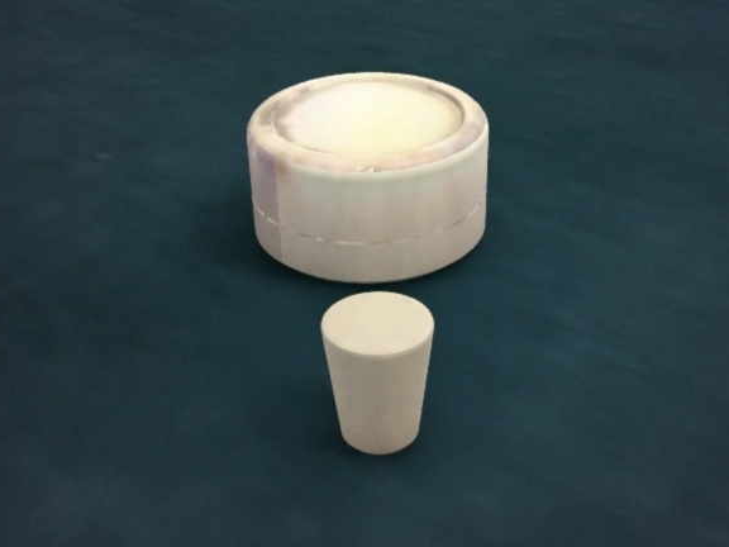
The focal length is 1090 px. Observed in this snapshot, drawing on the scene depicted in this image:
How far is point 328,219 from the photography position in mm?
250

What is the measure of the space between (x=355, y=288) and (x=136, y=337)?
0.171 ft

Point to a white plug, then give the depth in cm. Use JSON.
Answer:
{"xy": [394, 358], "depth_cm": 19.2}

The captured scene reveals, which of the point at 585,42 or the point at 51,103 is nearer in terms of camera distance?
the point at 51,103

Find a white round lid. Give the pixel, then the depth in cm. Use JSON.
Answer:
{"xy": [420, 148], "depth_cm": 24.8}

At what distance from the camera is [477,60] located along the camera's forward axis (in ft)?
1.253

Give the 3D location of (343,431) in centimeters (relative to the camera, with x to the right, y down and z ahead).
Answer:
(-0.4, 3.0, 20.9)

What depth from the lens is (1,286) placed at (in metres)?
0.263

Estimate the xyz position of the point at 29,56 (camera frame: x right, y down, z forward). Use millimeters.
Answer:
(-122, -79, 396)

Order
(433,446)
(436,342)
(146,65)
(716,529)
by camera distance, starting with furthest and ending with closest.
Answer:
(146,65), (436,342), (433,446), (716,529)

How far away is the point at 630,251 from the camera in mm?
269

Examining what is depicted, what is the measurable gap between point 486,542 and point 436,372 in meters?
0.049

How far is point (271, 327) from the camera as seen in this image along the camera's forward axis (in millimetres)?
245

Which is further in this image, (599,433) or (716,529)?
(599,433)

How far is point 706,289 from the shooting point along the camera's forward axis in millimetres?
254

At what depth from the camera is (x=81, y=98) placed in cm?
36.2

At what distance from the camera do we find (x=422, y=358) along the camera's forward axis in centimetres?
19.7

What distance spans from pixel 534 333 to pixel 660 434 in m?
0.040

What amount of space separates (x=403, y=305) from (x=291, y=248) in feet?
0.203
